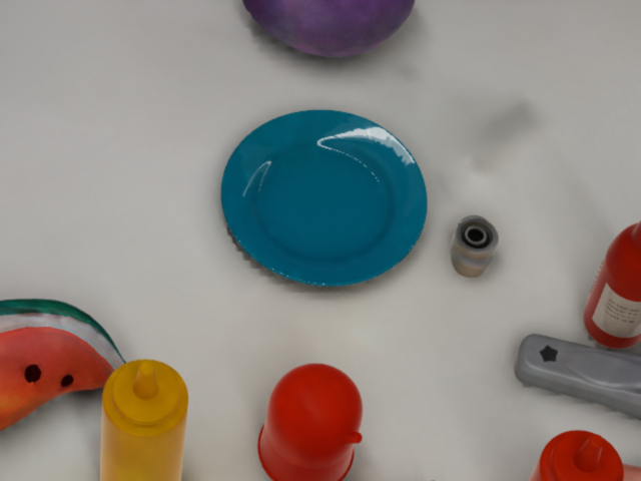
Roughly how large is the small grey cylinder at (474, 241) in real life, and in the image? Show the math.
Actual size ≈ 2.9 cm
Endpoints: (459, 274), (485, 218)
Size in the image = √((485 − 459)² + (274 − 218)²) = 62 px
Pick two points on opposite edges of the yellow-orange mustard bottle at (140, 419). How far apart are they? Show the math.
Actual size ≈ 3.5 cm
Endpoints: (101, 419), (186, 421)
Size in the image = √((186 − 101)² + (421 − 419)²) = 85 px
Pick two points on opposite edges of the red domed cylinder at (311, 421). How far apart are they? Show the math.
Actual size ≈ 4.1 cm
Endpoints: (265, 421), (361, 421)
Size in the image = 361 − 265 = 96 px
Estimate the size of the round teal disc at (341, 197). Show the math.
Actual size ≈ 9.9 cm
Endpoints: (221, 197), (426, 197)
Size in the image = 426 − 221 = 205 px
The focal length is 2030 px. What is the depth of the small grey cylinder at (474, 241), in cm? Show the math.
Distance = focal length × actual size / size in the image = 2030 × 2.9 / 62 = 95.0 cm
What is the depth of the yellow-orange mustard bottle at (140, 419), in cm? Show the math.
Distance = focal length × actual size / size in the image = 2030 × 3.5 / 85 = 83.6 cm
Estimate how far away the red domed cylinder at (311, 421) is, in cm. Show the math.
Distance = focal length × actual size / size in the image = 2030 × 4.1 / 96 = 86.7 cm
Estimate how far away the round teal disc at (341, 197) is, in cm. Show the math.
Distance = focal length × actual size / size in the image = 2030 × 9.9 / 205 = 98.0 cm
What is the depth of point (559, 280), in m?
0.97
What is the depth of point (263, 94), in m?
1.01
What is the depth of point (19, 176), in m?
0.97
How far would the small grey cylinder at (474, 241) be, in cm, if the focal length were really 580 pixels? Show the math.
Distance = focal length × actual size / size in the image = 580 × 2.9 / 62 = 27.1 cm
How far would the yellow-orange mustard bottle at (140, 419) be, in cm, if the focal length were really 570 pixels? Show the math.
Distance = focal length × actual size / size in the image = 570 × 3.5 / 85 = 23.5 cm
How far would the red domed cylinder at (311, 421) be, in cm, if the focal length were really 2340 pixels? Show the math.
Distance = focal length × actual size / size in the image = 2340 × 4.1 / 96 = 99.9 cm
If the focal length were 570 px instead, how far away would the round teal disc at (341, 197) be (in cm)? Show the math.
Distance = focal length × actual size / size in the image = 570 × 9.9 / 205 = 27.5 cm
